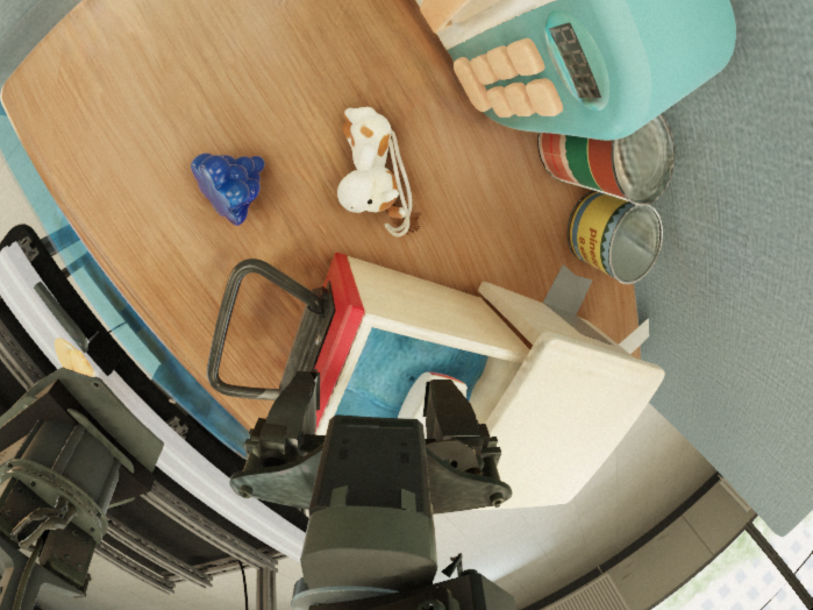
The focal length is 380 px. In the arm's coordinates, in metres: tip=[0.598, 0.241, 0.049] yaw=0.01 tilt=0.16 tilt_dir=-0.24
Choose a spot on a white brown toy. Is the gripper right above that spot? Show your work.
White brown toy: at (370, 143)
Going straight down, the gripper lands at: (357, 335)
Error right in the picture ≈ 0.012 m
Error up in the picture ≈ 0.110 m
Picture right, in the arm's axes = (cos(yaw), sin(yaw)) = (cos(0.01), sin(0.01)) = (1.000, 0.010)
Picture up, in the arm's axes = (-sin(yaw), cos(yaw)) = (-0.010, 1.000)
Move = error right × picture right + error up × picture up = 0.012 × (1.000, 0.010) + 0.110 × (-0.010, 1.000) = (0.011, 0.110) m
Target = tip + move = (0.598, 0.241) + (0.011, 0.110) = (0.609, 0.351) m
Length of the move = √(0.011² + 0.110²) = 0.111 m
Lined up (within 0.02 m)? 0.111 ≥ 0.02, so no
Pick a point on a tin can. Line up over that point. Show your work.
Tin can: at (619, 228)
Going straight down, the gripper lands at: (357, 335)
Error right in the picture ≈ 0.186 m
Error up in the picture ≈ 0.064 m
Picture right, in the arm's axes = (cos(yaw), sin(yaw)) = (cos(0.01), sin(0.01)) = (1.000, 0.010)
Picture up, in the arm's axes = (-sin(yaw), cos(yaw)) = (-0.010, 1.000)
Move = error right × picture right + error up × picture up = 0.186 × (1.000, 0.010) + 0.064 × (-0.010, 1.000) = (0.185, 0.066) m
Target = tip + move = (0.598, 0.241) + (0.185, 0.066) = (0.783, 0.307) m
Length of the move = √(0.185² + 0.066²) = 0.196 m
Lined up before the move (within 0.02 m)? 0.196 ≥ 0.02, so no
